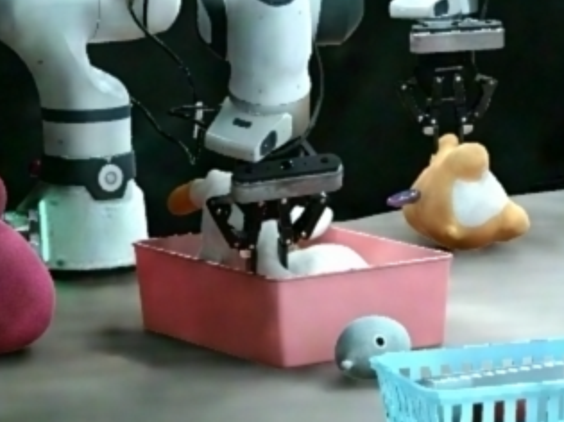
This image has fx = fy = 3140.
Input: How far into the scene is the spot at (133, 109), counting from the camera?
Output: about 13.9 ft
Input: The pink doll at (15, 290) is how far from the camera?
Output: about 11.4 ft
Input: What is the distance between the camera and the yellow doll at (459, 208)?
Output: about 13.3 ft
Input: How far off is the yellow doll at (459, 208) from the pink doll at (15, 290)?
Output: about 2.6 ft
